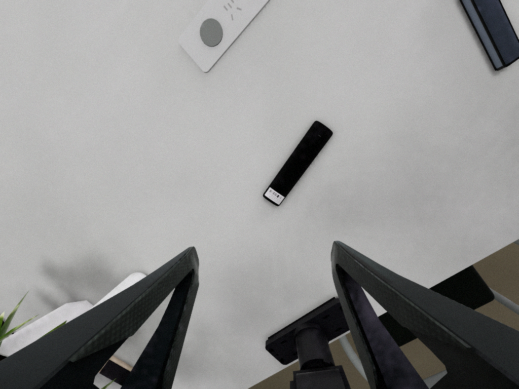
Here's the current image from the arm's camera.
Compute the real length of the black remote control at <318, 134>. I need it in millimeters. In real life, the black remote control at <318, 134> is about 147 mm long.
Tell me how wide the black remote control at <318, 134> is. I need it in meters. The span of the black remote control at <318, 134> from edge to edge is 0.035 m.
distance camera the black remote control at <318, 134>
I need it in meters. The black remote control at <318, 134> appears at a camera distance of 0.251 m.
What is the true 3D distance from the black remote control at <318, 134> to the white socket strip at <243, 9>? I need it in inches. Going straight from the black remote control at <318, 134> to the white socket strip at <243, 9> covers 8.0 in.
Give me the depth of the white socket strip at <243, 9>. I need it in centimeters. The depth of the white socket strip at <243, 9> is 22.9 cm.
